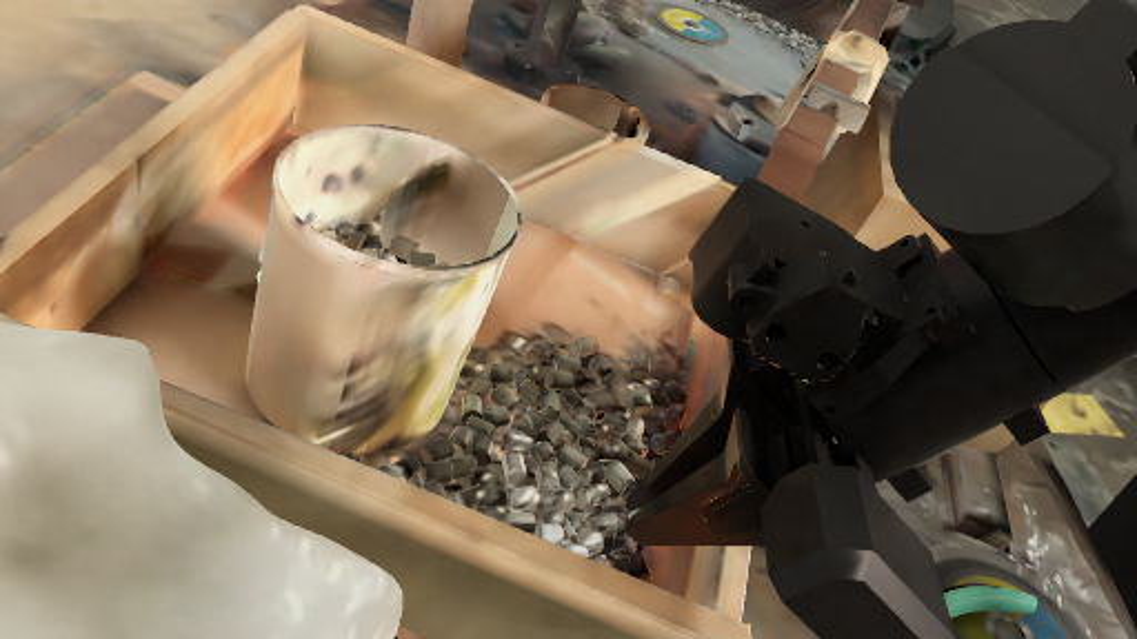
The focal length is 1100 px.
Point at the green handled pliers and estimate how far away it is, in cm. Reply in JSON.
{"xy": [969, 602], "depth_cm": 50.2}
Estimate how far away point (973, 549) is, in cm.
55.0
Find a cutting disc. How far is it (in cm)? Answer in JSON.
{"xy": [709, 27], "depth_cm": 100.1}
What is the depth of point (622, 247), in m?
0.641
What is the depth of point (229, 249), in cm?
54.6
